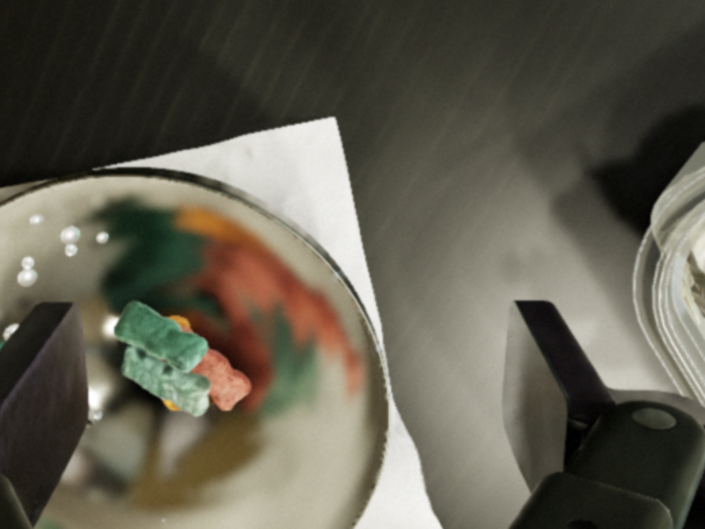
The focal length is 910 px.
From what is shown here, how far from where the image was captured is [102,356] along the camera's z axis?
0.275m

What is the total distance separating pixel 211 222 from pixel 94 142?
0.143 feet

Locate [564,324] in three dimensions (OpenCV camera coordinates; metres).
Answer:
(0.031, 0.009, 0.135)

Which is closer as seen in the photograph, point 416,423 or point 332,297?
point 332,297

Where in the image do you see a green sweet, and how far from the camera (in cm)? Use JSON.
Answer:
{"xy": [190, 352], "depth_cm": 25.3}

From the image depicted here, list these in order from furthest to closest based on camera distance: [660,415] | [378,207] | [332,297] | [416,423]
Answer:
[416,423] → [378,207] → [332,297] → [660,415]

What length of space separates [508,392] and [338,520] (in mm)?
110

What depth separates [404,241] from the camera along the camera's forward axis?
0.272 metres

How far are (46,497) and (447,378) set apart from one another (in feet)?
0.573

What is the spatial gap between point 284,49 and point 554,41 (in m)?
0.075

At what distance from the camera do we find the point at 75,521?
0.852 feet

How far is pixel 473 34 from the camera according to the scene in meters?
0.253

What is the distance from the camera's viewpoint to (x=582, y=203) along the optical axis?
0.269 meters

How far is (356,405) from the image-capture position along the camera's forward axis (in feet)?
0.818

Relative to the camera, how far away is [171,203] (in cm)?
24.6

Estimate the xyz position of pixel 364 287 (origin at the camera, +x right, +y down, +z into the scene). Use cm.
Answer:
(0.4, 0.7, 27.3)

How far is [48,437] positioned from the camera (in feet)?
0.422

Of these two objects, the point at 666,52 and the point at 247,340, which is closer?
the point at 666,52
